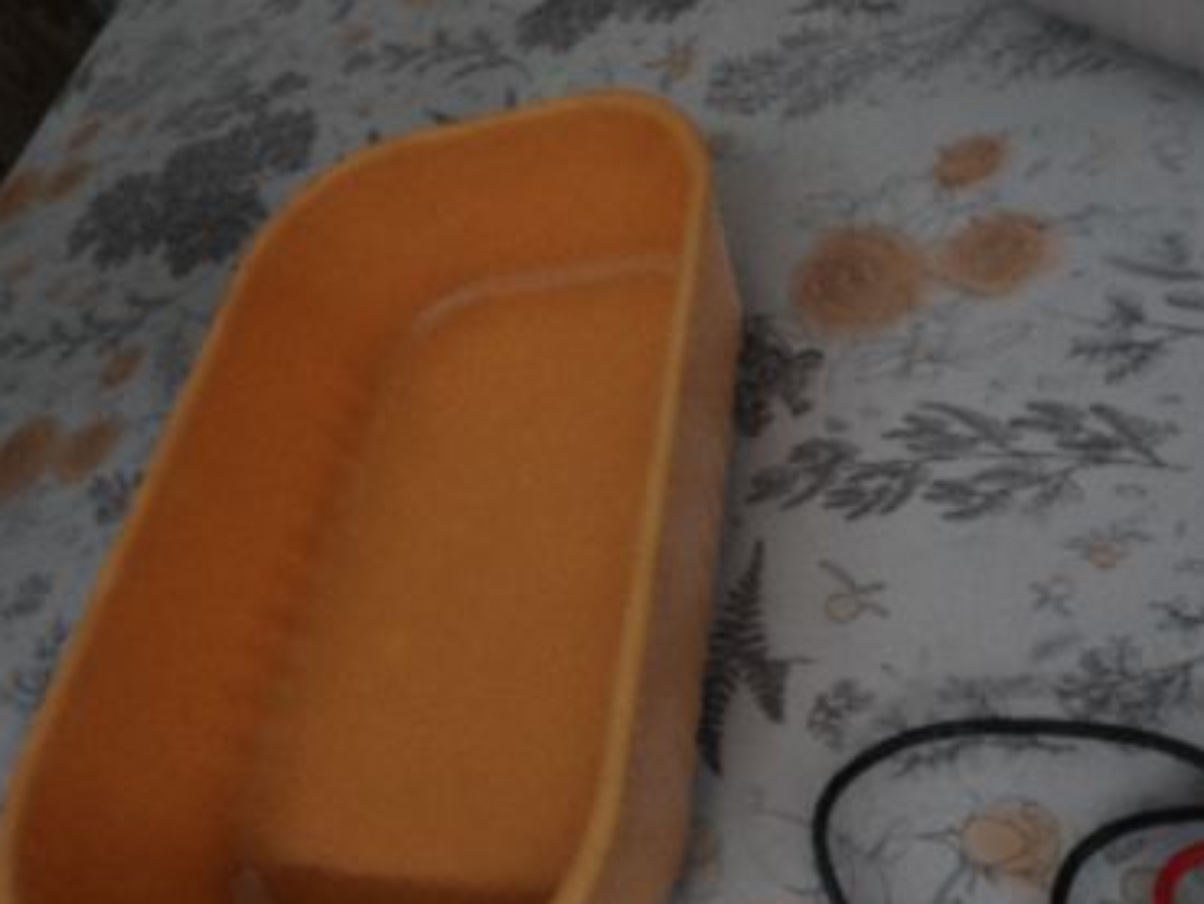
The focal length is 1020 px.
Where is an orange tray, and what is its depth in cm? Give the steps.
Position in the image: (393, 722)
Edges: (130, 503), (717, 567)
Apparent size = √((717 − 130)² + (567 − 503)²) = 590 px
Actual size ≈ 16.5 cm
Distance = focal length × actual size ÷ apparent size = 1020 × 16.5 ÷ 590 = 28.5 cm
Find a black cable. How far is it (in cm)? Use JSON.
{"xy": [859, 765], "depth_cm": 20.6}
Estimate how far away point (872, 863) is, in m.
0.226
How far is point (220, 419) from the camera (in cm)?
30.8
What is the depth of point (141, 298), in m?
0.469
